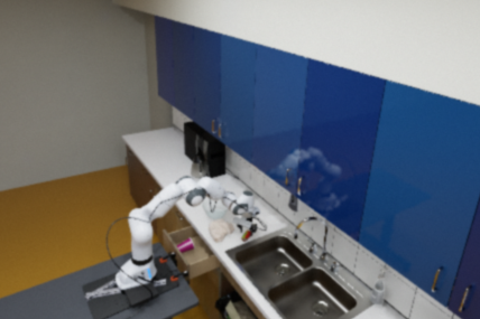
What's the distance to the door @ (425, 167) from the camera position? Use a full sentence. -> Seen from the camera, the door @ (425, 167) lies at a depth of 1.34 m.
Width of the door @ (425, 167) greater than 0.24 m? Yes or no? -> yes
